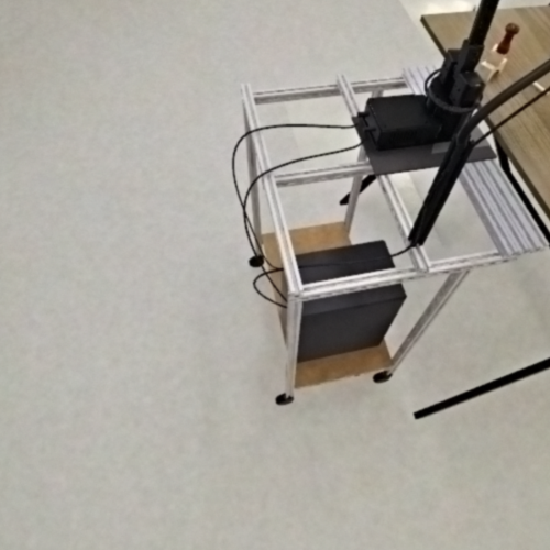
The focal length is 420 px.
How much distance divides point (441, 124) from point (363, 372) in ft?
2.171

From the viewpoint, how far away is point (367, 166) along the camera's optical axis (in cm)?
78.9

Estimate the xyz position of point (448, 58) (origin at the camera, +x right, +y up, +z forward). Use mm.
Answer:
(309, 379, 711)

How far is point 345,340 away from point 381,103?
568 mm

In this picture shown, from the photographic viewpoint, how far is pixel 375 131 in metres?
0.755

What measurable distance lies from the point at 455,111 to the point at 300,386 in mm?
751

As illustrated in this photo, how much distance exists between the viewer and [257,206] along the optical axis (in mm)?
1204

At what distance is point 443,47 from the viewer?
0.946 m

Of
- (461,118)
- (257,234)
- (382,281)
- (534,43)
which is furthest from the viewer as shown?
(257,234)

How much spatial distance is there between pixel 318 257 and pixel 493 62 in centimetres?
56.4

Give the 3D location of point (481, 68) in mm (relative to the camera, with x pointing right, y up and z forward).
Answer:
(454, 448, 875)

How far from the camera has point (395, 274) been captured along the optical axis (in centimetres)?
67.8

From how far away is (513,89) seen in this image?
44.0 centimetres

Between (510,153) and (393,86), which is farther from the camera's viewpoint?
(393,86)

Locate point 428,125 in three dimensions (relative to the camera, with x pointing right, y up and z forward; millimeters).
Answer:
(284, 270, 740)

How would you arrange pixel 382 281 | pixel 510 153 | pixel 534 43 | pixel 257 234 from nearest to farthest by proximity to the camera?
1. pixel 382 281
2. pixel 510 153
3. pixel 534 43
4. pixel 257 234

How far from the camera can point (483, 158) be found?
0.762 meters

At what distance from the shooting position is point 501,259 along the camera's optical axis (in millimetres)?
682

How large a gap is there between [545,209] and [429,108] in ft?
0.911

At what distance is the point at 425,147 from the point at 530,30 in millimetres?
545

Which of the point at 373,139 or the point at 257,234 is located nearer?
the point at 373,139

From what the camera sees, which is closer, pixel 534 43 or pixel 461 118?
pixel 461 118

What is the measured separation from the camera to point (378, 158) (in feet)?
2.506
